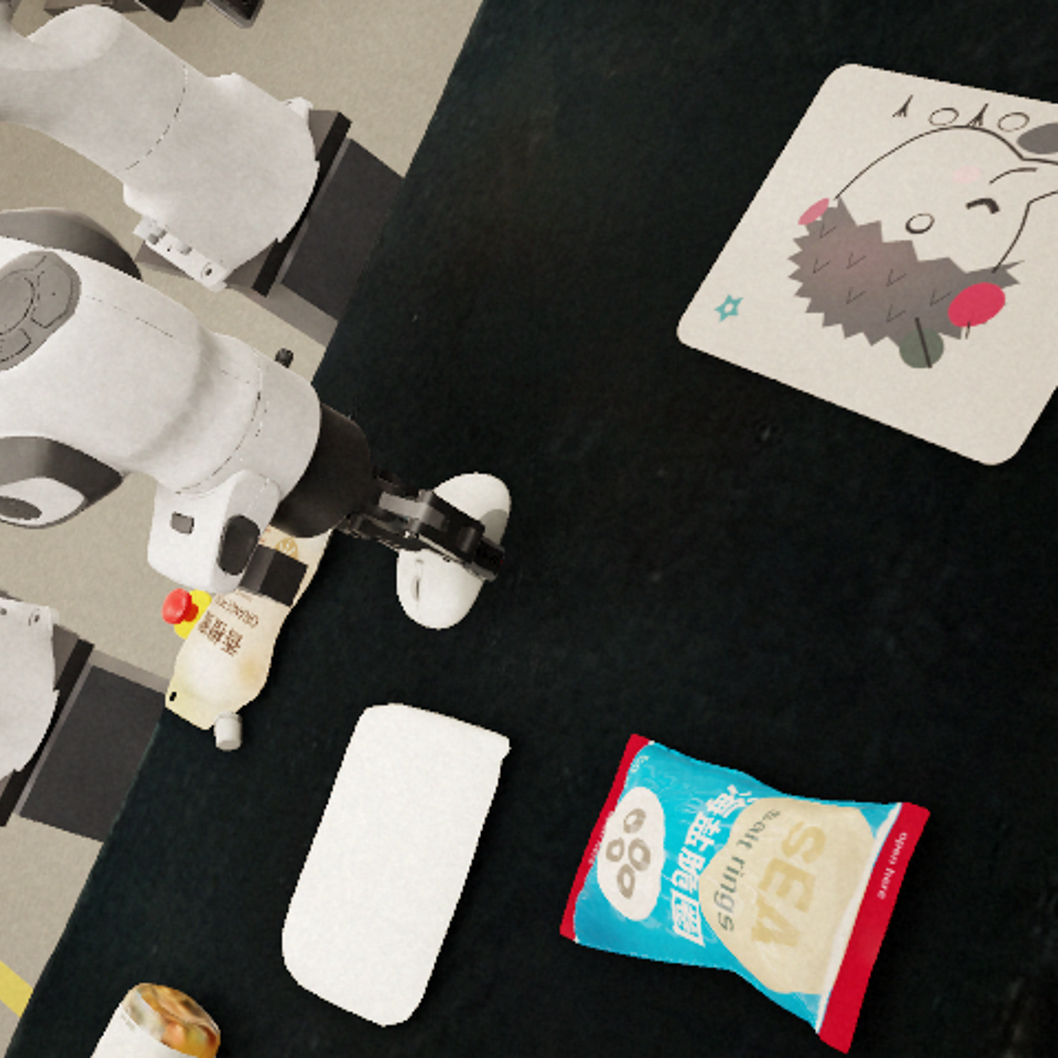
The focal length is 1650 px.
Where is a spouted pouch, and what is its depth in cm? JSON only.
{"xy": [210, 695], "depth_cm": 123.9}
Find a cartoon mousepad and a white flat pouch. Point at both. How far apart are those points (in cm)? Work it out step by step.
Cartoon mousepad: at (924, 181), depth ≈ 97.9 cm
White flat pouch: at (411, 805), depth ≈ 105.4 cm
Offset across the image ≈ 48.6 cm
Depth offset = 105.4 - 97.9 = 7.5 cm
Distance = √(offset across the image² + depth offset²) = √(48.6² + 7.5²) = 49.2 cm
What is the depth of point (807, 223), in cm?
102.8
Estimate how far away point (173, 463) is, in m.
0.859
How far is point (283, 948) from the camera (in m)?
1.092
